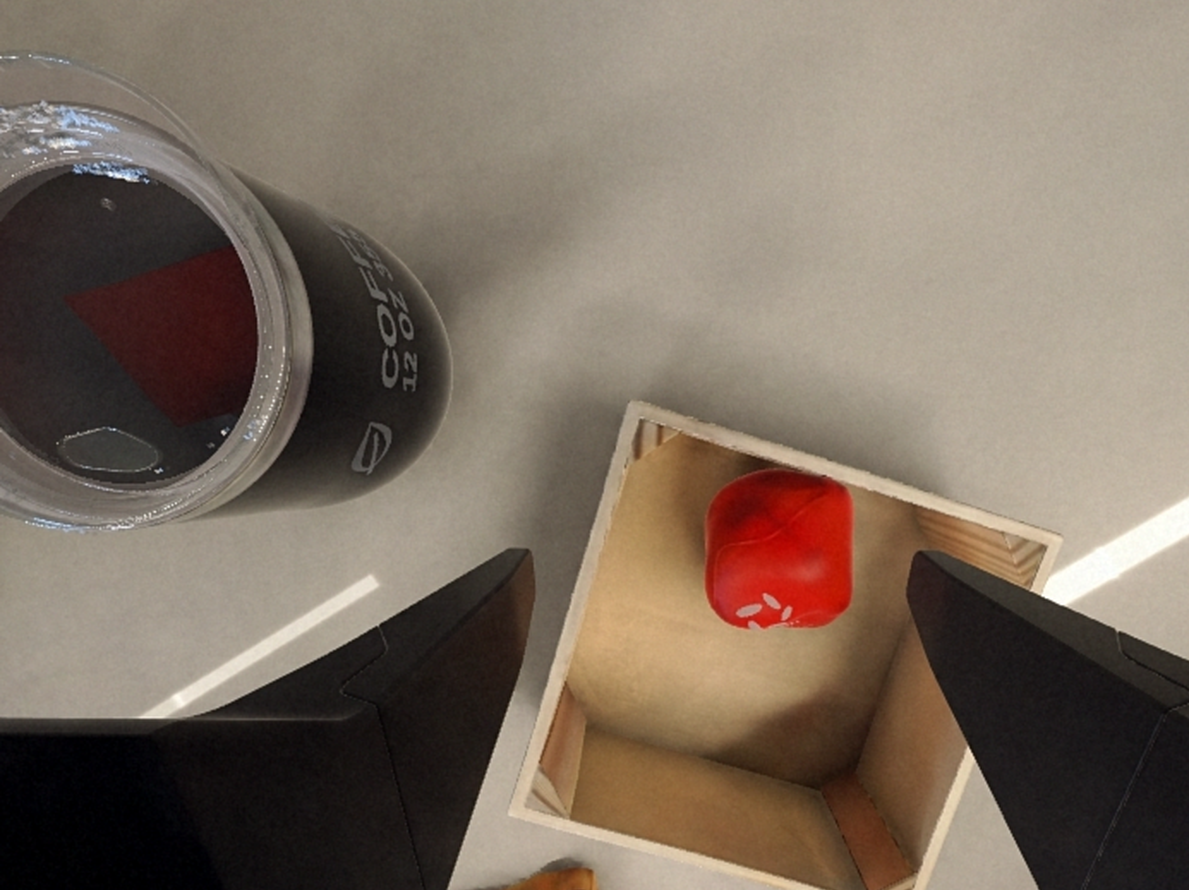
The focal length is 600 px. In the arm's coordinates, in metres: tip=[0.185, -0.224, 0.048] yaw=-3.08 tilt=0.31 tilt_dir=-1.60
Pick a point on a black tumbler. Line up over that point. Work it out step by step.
Black tumbler: pixel (326, 426)
Where the gripper would land: (683, 498)
Gap right in the picture ≈ -0.085 m
Gap up in the picture ≈ 0.027 m
Picture right, in the arm's axes = (cos(yaw), sin(yaw)) = (cos(-3.08), sin(-3.08)) = (-0.998, -0.062)
Picture up, in the arm's axes = (-sin(yaw), cos(yaw)) = (0.062, -0.998)
Move = gap right × picture right + gap up × picture up = -0.085 × (-0.998, -0.062) + 0.027 × (0.062, -0.998) = (0.087, -0.022) m
New position = tip + move = (0.185, -0.224) + (0.087, -0.022) = (0.272, -0.246) m
Length of the move = √(0.087² + (-0.022)²) = 0.090 m
Lined up already (within 0.02 m)? 0.090 ≥ 0.02, so no
